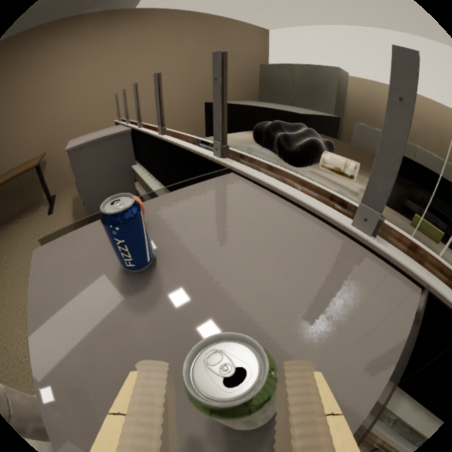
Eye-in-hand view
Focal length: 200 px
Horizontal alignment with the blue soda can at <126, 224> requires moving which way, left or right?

left

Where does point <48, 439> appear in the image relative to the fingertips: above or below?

below

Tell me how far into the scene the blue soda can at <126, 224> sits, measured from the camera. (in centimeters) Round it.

25 cm

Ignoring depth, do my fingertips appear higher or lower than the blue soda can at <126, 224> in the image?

lower

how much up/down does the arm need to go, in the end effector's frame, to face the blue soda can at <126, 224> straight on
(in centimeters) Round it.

up: 6 cm

